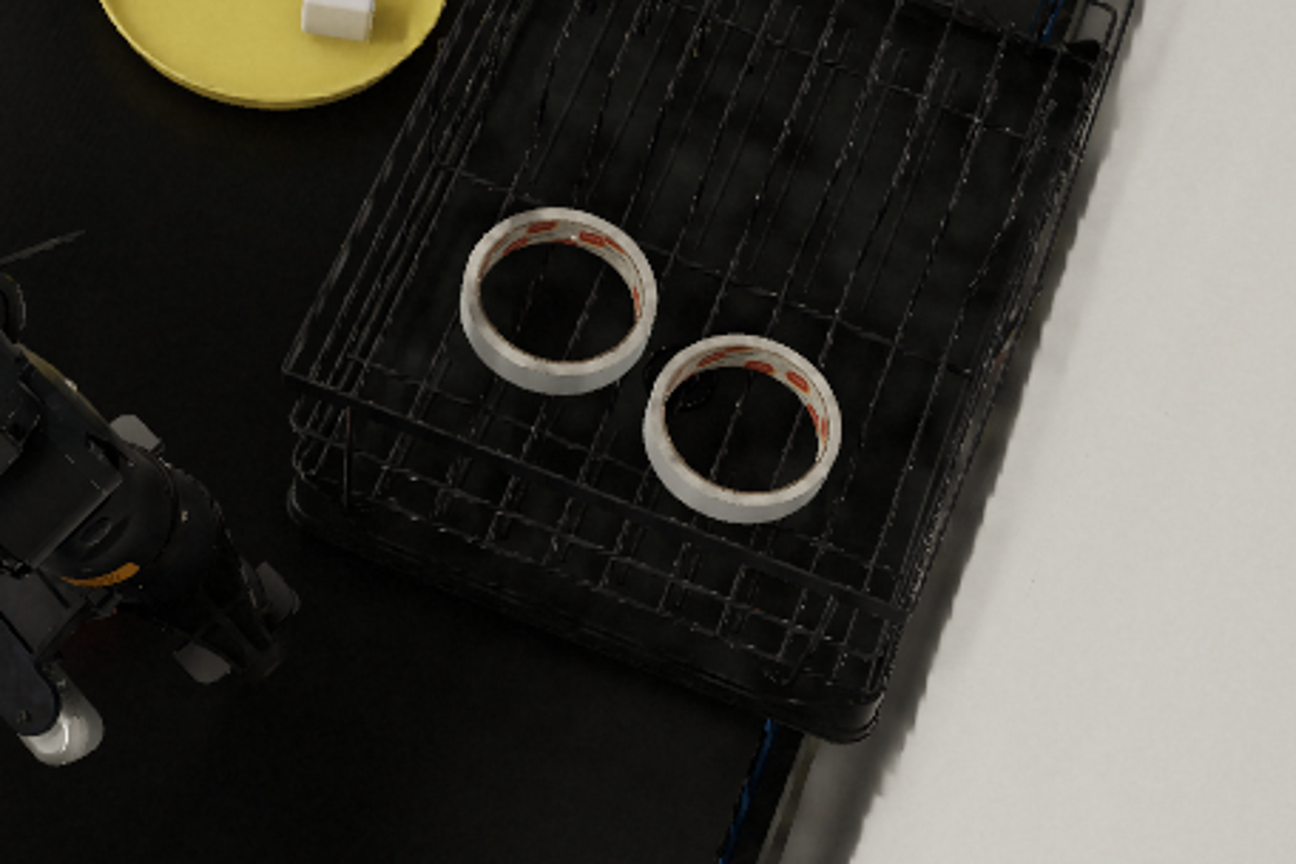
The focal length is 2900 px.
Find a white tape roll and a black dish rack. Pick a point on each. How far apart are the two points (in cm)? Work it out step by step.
White tape roll: pixel (643, 302), depth ≈ 136.5 cm
Black dish rack: pixel (896, 143), depth ≈ 147.9 cm
Gap across the image ≈ 16.3 cm
Depth gap = 147.9 − 136.5 = 11.4 cm
Total distance = √(gap across the image² + depth gap²) = √(16.3² + 11.4²) = 19.9 cm
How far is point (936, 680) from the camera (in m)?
1.30
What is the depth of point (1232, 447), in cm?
72.8
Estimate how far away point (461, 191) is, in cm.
143.4
